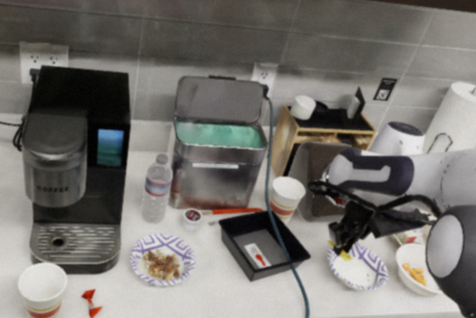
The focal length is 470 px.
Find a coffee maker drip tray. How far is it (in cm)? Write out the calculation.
Position in the image: (102, 254)
Edges: (29, 247), (120, 250)
Size in the image = √((120 − 29)² + (250 − 247)²) = 91 px
Actual size ≈ 19.7 cm
Depth = focal length × actual size ÷ size in the image = 470 × 19.7 ÷ 91 = 101.7 cm
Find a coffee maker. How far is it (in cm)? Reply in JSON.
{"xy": [77, 104], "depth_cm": 98.9}
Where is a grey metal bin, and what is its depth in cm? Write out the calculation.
Position in the image: (222, 116)
Edges: (217, 75), (217, 209)
Size in the image = 209 − 75 = 134 px
Actual size ≈ 35.6 cm
Depth = focal length × actual size ÷ size in the image = 470 × 35.6 ÷ 134 = 124.9 cm
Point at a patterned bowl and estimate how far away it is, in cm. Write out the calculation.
Position in the image: (145, 268)
Edges: (130, 259), (195, 259)
Size in the image = 195 − 130 = 65 px
Actual size ≈ 14.7 cm
Depth = focal length × actual size ÷ size in the image = 470 × 14.7 ÷ 65 = 106.3 cm
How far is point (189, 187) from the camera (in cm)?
122.5
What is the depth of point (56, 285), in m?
0.940
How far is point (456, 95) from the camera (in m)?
1.373
